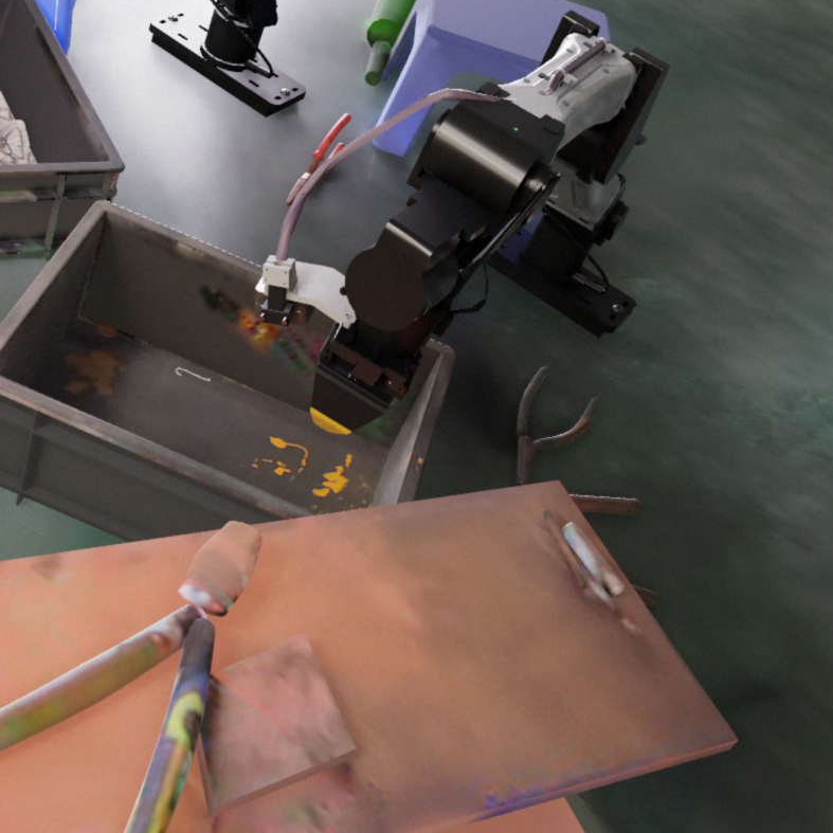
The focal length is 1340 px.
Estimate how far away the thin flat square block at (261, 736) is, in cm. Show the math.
Real span ≈ 7.3 cm
Opposite edges: (230, 664), (284, 787)
Span in pixels = √((284 - 230)² + (787 - 664)²) = 134 px
Depth = focal length · real span / span in pixels = 1340 · 7.3 / 134 = 73.0 cm
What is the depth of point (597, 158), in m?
1.105
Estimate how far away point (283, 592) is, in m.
0.816
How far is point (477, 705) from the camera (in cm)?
79.5
